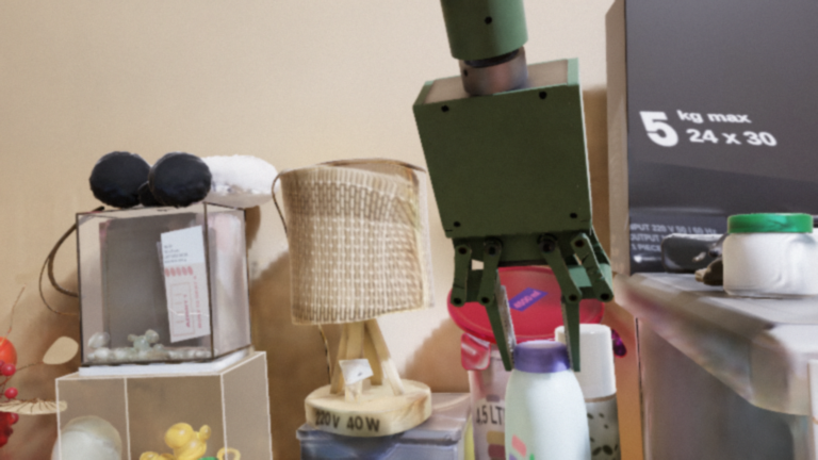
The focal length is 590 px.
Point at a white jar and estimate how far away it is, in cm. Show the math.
Location: (746, 263)
Edge pixels: (770, 232), (770, 297)
Size in pixels = 297 - 232 = 65 px
Physical size ≈ 3.7 cm
Distance = focal length * physical size / size in pixels = 590 * 3.7 / 65 = 33.6 cm
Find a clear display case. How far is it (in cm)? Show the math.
Location: (136, 304)
Edge pixels: (142, 206), (149, 373)
Size in pixels = sqrt((149 - 142)^2 + (373 - 206)^2) = 167 px
Physical size ≈ 18.0 cm
Distance = focal length * physical size / size in pixels = 590 * 18.0 / 167 = 63.6 cm
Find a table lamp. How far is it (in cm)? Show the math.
Location: (338, 224)
Edge pixels: (351, 158), (371, 436)
Size in pixels = sqrt((371 - 351)^2 + (436 - 158)^2) = 279 px
Physical size ≈ 27.2 cm
Distance = focal length * physical size / size in pixels = 590 * 27.2 / 279 = 57.5 cm
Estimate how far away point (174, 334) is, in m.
0.633
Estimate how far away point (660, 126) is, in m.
0.584
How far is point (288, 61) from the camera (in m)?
0.800
